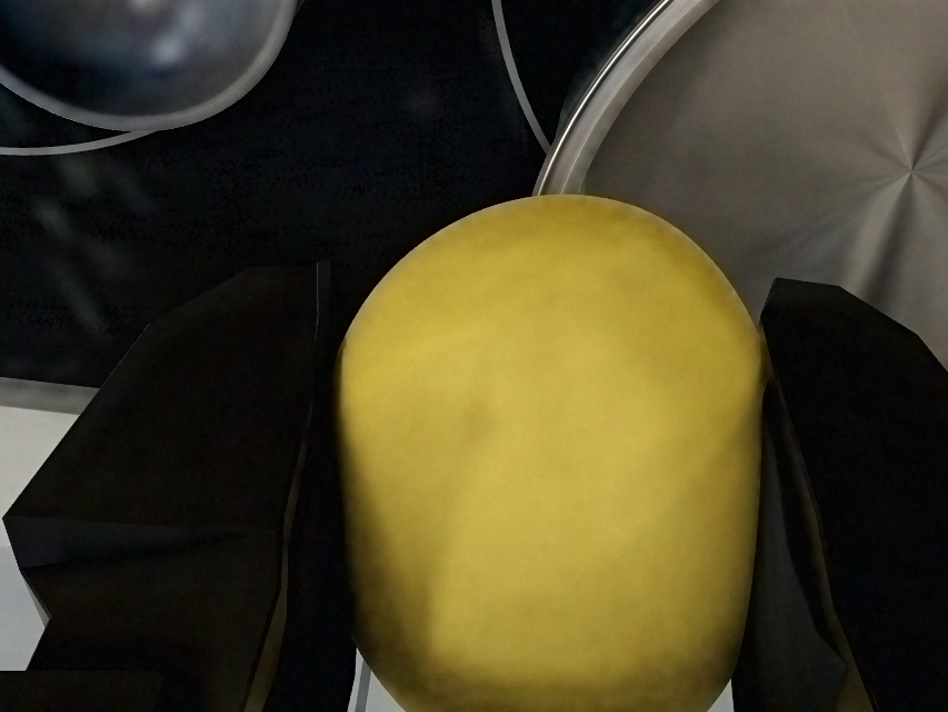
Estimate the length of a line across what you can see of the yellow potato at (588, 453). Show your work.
Actual size ≈ 2.7 cm
Edges: (330, 453), (761, 453)
Size in pixels = 761 − 330 = 431 px
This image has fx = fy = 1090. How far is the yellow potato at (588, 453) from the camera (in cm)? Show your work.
Depth = focal length × actual size / size in pixels = 1090 × 2.7 / 431 = 6.8 cm
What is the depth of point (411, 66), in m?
0.13
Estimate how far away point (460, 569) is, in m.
0.06
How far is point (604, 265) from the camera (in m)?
0.07
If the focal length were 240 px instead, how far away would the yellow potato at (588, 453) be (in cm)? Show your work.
Depth = focal length × actual size / size in pixels = 240 × 2.7 / 431 = 1.5 cm
